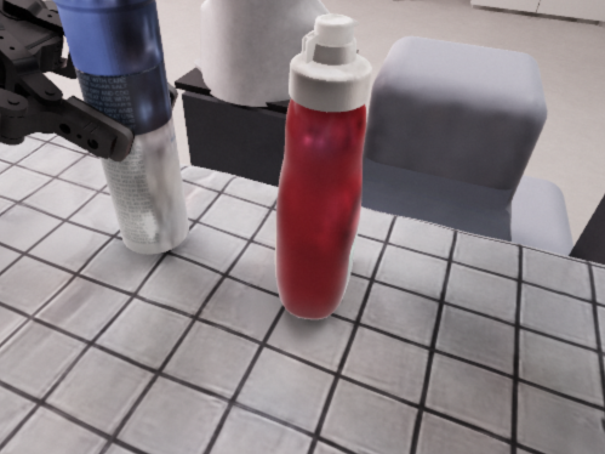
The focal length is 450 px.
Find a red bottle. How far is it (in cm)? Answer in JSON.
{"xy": [319, 166], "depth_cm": 21.6}
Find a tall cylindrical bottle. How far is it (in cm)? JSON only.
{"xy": [152, 206], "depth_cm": 28.2}
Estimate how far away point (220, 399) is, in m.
0.242
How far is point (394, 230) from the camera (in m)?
0.350
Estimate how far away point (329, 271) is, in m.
0.247
